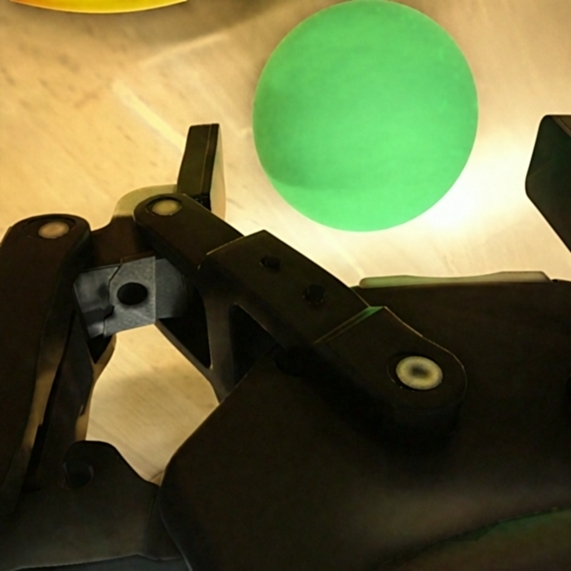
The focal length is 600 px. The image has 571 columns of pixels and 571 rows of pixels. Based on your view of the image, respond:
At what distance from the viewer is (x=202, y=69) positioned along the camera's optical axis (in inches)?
7.11

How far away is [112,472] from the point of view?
73mm

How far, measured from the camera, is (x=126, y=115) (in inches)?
7.38

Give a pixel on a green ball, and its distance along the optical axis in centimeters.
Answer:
[371, 87], 13.3 centimeters

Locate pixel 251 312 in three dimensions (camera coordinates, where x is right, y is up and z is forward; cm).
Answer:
(-0.5, -0.4, 8.2)

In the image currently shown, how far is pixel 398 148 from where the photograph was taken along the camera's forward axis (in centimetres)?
13.6

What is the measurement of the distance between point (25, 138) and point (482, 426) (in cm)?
17.2

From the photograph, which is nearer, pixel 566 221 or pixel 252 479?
pixel 252 479

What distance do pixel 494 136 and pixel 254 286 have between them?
0.152m

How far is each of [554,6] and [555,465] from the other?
16.0 cm

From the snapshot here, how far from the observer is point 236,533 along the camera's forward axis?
59 millimetres

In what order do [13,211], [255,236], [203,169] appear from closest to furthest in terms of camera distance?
[255,236] → [203,169] → [13,211]

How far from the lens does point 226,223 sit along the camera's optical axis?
0.329ft

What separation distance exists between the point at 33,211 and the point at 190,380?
0.326 feet

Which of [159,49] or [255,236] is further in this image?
[159,49]

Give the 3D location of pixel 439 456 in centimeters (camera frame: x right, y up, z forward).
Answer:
(1.7, -1.9, 6.6)

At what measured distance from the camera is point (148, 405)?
27.0cm

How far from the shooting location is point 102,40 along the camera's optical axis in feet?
0.569
